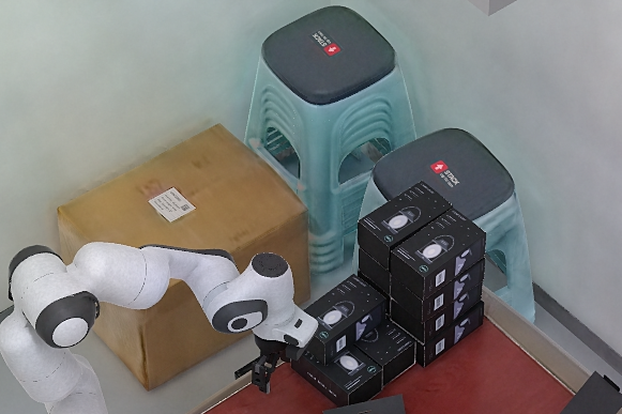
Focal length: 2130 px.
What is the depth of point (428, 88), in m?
5.657
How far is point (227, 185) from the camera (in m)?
5.551
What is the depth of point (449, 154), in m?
5.340
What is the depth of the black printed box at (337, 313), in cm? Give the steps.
True size ~ 12.2 cm
Endpoints: (323, 295), (358, 341)
Apparent size = sqrt((358 - 323)**2 + (341 - 295)**2) = 58 px
Distance from the camera = focal length * true size / apparent size = 2130 * 12.2 / 58 = 448.0 cm
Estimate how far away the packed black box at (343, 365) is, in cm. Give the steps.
True size ~ 12.3 cm
Endpoints: (321, 393), (358, 348)
Apparent size = sqrt((358 - 321)**2 + (393 - 348)**2) = 58 px
Distance from the camera = focal length * true size / apparent size = 2130 * 12.3 / 58 = 451.7 cm
